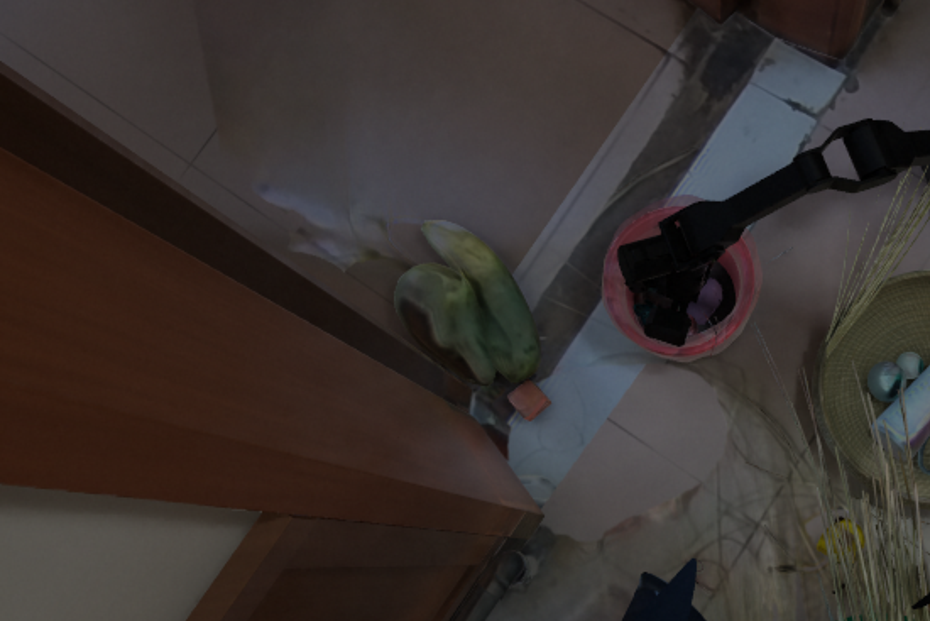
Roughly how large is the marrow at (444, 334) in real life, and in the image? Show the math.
True size ≈ 18.2 cm
Opposite edges: (424, 264), (455, 373)
Apparent size = sqrt((455 - 424)^2 + (373 - 264)^2) = 113 px
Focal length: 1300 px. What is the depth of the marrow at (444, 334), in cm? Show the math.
Depth = focal length * true size / apparent size = 1300 * 18.2 / 113 = 209.4 cm
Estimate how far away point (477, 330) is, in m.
2.070
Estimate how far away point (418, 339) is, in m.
2.079
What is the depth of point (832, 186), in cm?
169.9
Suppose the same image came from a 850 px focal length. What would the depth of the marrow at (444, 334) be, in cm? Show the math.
Depth = focal length * true size / apparent size = 850 * 18.2 / 113 = 136.9 cm
